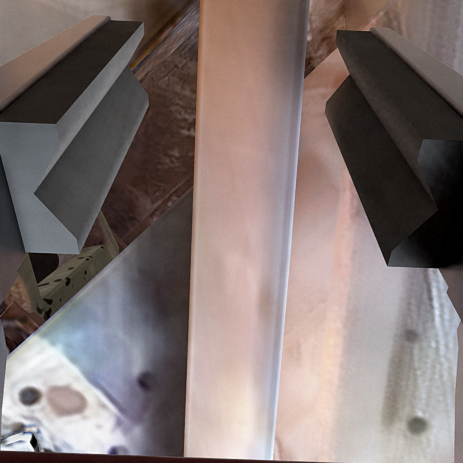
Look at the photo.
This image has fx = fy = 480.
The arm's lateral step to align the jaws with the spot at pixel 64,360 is 0.066 m to the left.
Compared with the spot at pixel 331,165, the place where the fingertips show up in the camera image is higher.
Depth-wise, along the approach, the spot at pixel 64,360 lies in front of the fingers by 0.006 m.
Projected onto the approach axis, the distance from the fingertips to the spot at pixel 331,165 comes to 0.036 m.
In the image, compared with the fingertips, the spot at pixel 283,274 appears lower.
